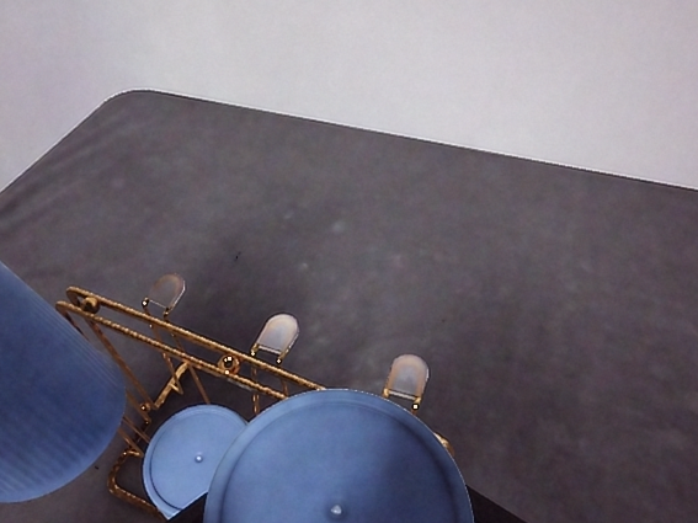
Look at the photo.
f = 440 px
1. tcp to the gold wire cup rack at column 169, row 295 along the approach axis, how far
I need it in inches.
Roughly 6.9 in.
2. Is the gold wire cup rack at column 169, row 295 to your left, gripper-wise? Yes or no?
Yes.
